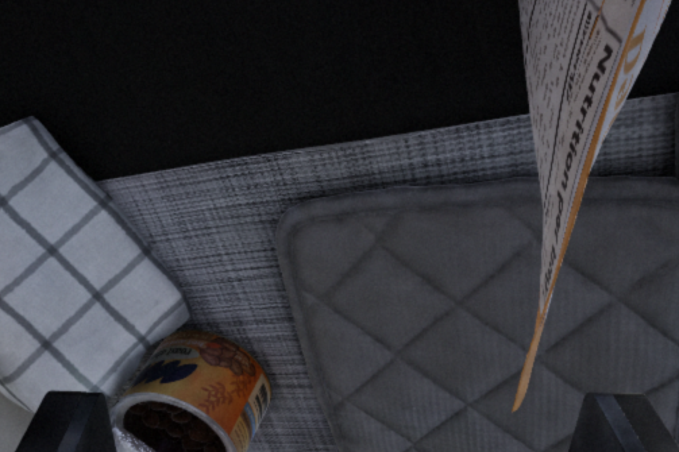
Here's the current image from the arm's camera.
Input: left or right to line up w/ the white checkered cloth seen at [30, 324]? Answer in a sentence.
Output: Relative to the gripper, the white checkered cloth seen at [30, 324] is on the left.
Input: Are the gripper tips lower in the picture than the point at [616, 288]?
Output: Yep.
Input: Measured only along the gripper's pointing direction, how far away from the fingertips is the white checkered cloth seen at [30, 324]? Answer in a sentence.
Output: The fingertips would come level with the white checkered cloth seen at [30, 324] after a forward move of 0.226 meters.
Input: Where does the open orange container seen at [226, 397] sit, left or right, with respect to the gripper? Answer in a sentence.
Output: To center on the open orange container seen at [226, 397], the arm must translate left.
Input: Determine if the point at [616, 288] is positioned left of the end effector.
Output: nope
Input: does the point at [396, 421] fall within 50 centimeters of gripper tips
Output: yep
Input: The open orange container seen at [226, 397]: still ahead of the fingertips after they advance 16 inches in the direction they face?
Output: nope
